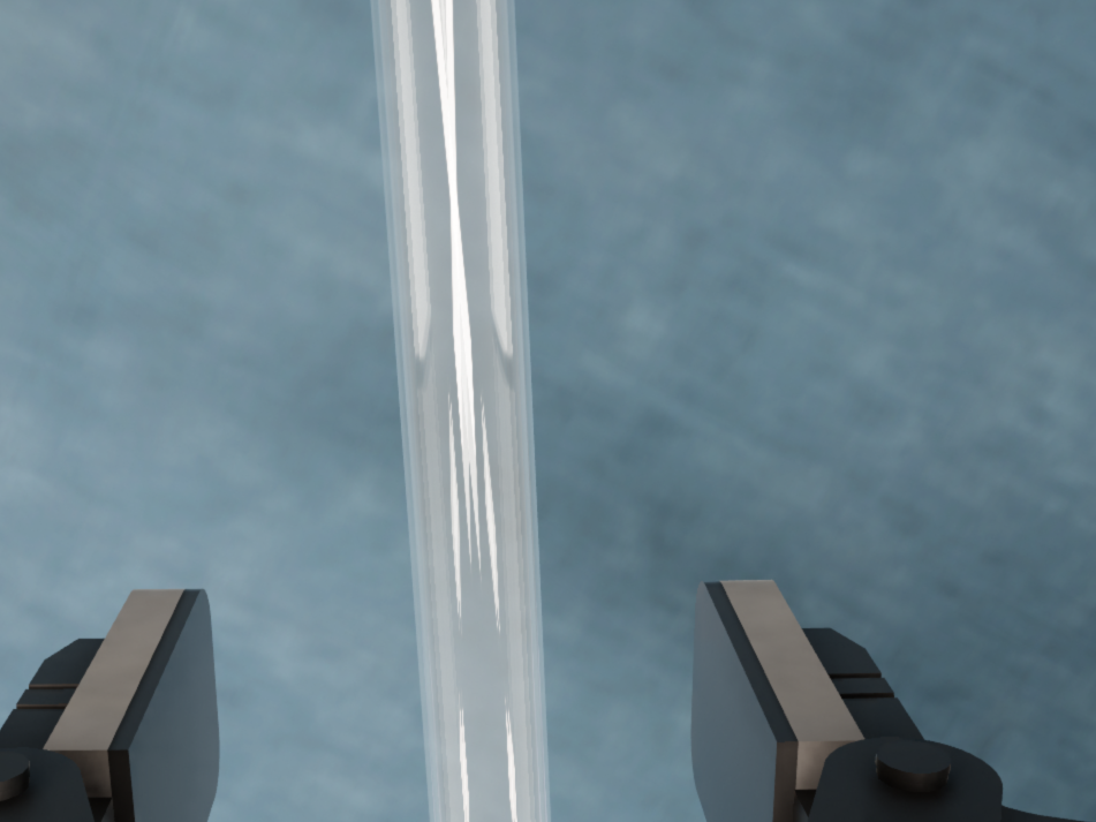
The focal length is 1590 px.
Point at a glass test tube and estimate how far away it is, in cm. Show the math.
Position in the image: (477, 255)
Endpoints: (403, 455), (534, 445)
Size in the image = sqrt((534 - 403)^2 + (455 - 445)^2) = 131 px
Physical size: about 1.9 cm
Distance from the camera = focal length * physical size / size in the image = 1590 * 1.9 / 131 = 23.1 cm
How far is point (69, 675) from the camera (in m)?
0.14
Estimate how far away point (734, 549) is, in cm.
25.4
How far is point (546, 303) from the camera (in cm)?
24.2
